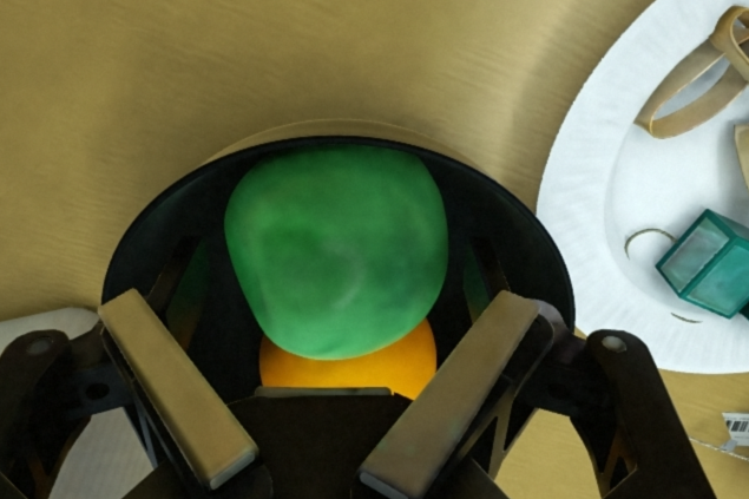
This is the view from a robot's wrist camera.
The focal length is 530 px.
[INFO] pixel x=571, y=483 side relative to gripper (left/right): right
[INFO] the rubber band at x=744, y=46 relative offset (hand frame): right: 15.5 cm, then up: 5.7 cm, then forward: 4.7 cm
[INFO] Tool tip up/down in camera frame to the teal cube at x=733, y=251: down
